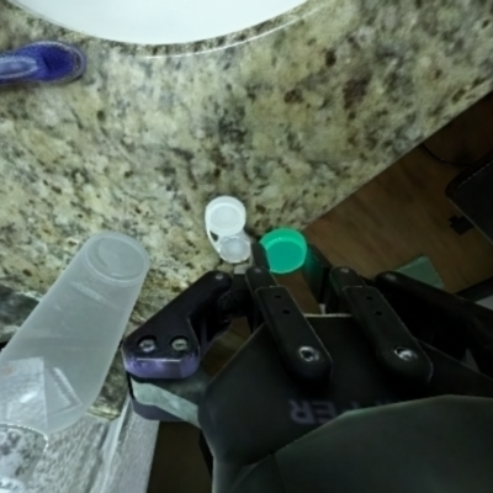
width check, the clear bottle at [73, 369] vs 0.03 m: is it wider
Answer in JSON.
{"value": true}
